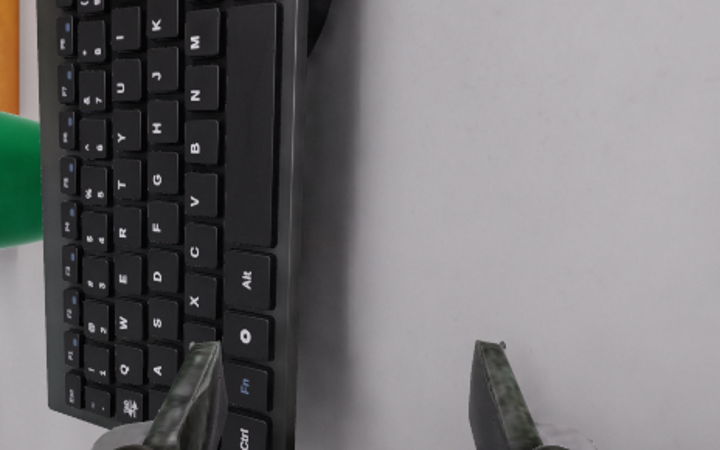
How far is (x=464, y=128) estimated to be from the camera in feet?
0.712

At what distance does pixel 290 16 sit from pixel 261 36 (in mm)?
12

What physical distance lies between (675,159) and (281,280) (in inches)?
5.07

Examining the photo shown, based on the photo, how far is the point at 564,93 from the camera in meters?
0.196

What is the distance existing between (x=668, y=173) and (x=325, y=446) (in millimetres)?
177

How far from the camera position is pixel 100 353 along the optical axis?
9.69 inches

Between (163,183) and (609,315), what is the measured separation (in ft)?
0.532

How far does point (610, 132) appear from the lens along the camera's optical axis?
0.614ft

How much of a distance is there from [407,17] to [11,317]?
14.97 inches

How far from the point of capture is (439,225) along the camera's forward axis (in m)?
0.224

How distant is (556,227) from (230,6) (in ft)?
0.431

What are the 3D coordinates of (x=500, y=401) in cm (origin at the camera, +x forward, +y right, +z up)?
(12.6, 3.0, -3.8)

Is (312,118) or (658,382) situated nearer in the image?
(658,382)

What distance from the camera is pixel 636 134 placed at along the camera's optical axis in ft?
0.599

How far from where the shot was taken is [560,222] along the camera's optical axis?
19.7 centimetres

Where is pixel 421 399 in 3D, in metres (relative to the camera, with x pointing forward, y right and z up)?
(0.231, 0.024, -0.069)

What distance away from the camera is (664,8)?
0.178 meters

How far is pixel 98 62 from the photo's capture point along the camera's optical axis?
0.776ft

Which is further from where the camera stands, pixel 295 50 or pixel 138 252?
pixel 138 252

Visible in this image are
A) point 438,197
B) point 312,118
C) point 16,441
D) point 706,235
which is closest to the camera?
point 706,235

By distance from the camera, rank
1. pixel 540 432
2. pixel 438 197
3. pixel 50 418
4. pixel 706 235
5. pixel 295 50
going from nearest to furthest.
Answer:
pixel 540 432 → pixel 706 235 → pixel 295 50 → pixel 438 197 → pixel 50 418

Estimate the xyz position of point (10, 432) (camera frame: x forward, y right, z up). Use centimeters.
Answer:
(45.5, -27.0, -16.0)

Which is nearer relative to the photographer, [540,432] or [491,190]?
[540,432]
